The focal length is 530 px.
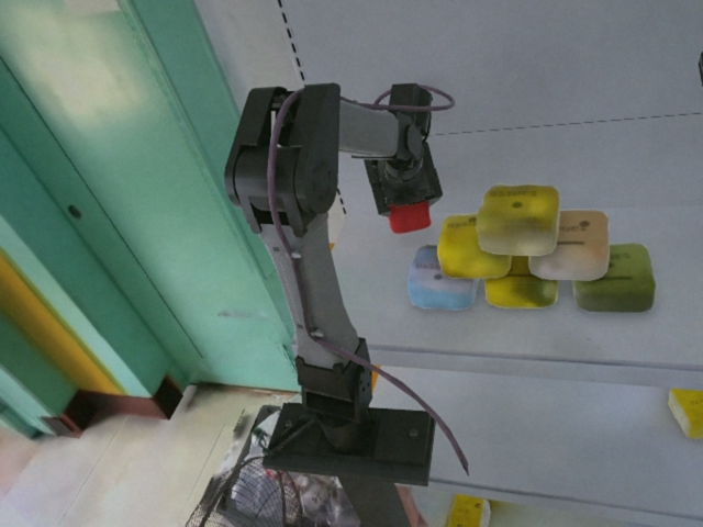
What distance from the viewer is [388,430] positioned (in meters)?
0.70

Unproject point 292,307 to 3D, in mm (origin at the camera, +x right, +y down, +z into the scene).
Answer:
(-65, 49, 582)

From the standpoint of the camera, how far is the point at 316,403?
0.67 m

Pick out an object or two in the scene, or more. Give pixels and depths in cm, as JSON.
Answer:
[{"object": "black wire floor fan", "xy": [266, 496], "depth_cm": 89.9}, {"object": "tissue pack", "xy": [533, 225], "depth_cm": 69.3}]

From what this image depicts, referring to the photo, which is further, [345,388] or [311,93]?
[345,388]

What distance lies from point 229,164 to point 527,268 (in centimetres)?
49.4

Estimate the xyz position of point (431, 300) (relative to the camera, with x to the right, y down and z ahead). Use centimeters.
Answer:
(12.7, 5.8, 84.2)

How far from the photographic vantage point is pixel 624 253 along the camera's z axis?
77.5 centimetres

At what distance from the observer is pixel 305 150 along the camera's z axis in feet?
1.55

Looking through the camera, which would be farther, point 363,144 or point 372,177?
point 372,177

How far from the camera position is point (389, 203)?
2.851ft

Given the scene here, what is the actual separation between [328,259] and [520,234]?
28.4cm

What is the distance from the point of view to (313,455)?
704 millimetres

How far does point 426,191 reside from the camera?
862 mm

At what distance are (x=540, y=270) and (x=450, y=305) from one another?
15.1 centimetres

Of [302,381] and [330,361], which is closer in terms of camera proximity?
[330,361]

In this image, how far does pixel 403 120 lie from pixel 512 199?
0.623 feet

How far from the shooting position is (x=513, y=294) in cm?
79.9
